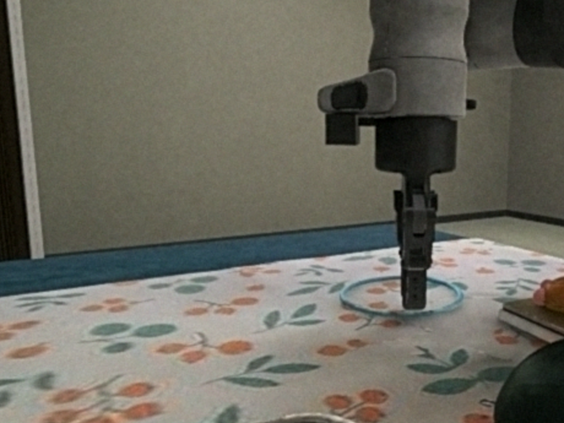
Prompt: The blue ring at column 379, row 312 or the point at column 83, row 255: which one is nearer the camera?
Response: blue ring at column 379, row 312

Prompt: The point at column 310, row 408 or the point at column 352, row 134: which one is nearer the camera?
Response: point at column 310, row 408

Prompt: The point at column 15, row 178 or the point at column 461, row 261: which one is nearer the camera?
Response: point at column 461, row 261

Prompt: How far is the point at column 426, row 158 from where the picture was taken, in inches? Digits only.
Response: 16.7

